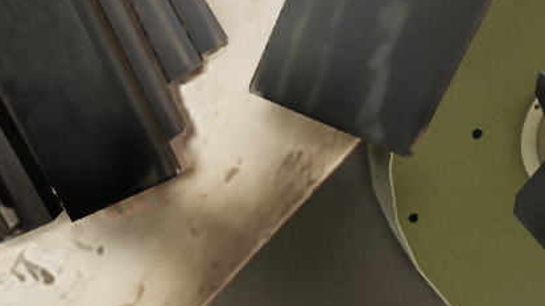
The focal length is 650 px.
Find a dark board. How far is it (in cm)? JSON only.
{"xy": [77, 115], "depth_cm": 25.1}
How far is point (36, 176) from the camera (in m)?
0.267
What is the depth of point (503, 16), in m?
0.758
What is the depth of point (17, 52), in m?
0.245
